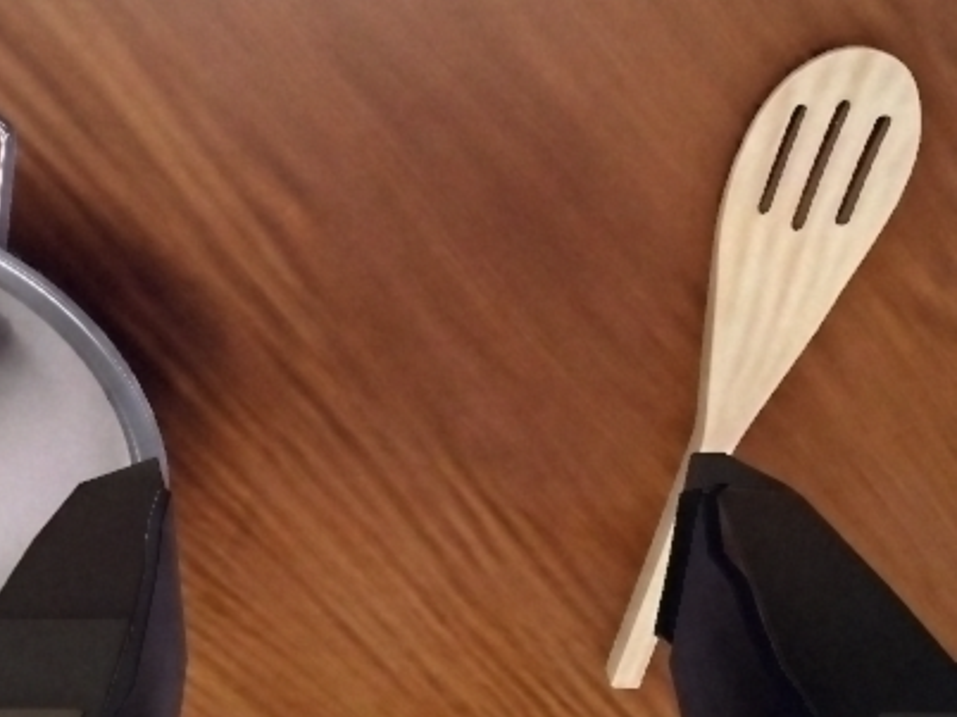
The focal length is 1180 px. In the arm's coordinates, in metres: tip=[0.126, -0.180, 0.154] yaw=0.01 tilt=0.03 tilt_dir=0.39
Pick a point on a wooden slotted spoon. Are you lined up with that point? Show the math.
Wooden slotted spoon: at (748, 337)
Where the gripper would land: (381, 204)
Offset right in the picture ≈ 0.068 m
Offset up in the picture ≈ -0.025 m
Picture right, in the arm's axes = (cos(yaw), sin(yaw)) = (cos(0.01), sin(0.01)) = (1.000, 0.010)
Picture up, in the arm's axes = (-sin(yaw), cos(yaw)) = (-0.010, 1.000)
Move = offset right * picture right + offset up * picture up = 0.068 * (1.000, 0.010) + (-0.025) * (-0.010, 1.000) = (0.068, -0.024) m
New position = tip + move = (0.126, -0.180) + (0.068, -0.024) = (0.194, -0.204) m
Length of the move = sqrt(0.068^2 + (-0.024)^2) = 0.072 m
Lined up (within 0.02 m)? 0.072 >= 0.02, so no
